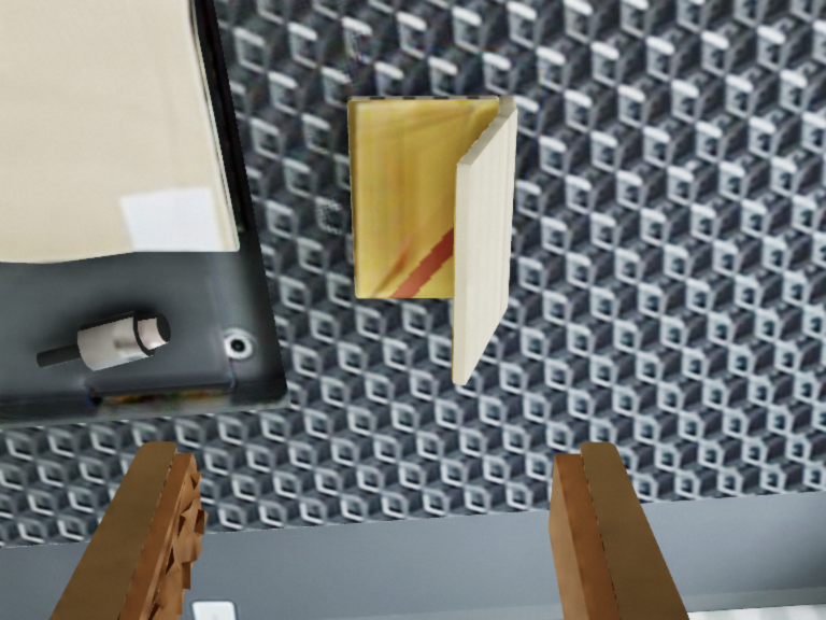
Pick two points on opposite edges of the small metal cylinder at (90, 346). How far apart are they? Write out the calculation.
Actual span: about 2.7 cm
Edges: (36, 361), (169, 326)
Span in pixels = sqrt((169 - 36)^2 + (361 - 326)^2) = 138 px
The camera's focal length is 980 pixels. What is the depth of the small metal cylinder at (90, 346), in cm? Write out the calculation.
Depth = focal length * actual span / span in pixels = 980 * 2.7 / 138 = 19.2 cm
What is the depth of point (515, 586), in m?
0.27
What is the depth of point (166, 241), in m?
0.17
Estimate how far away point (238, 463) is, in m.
0.20
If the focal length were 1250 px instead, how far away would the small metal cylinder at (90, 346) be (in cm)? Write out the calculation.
Depth = focal length * actual span / span in pixels = 1250 * 2.7 / 138 = 24.5 cm
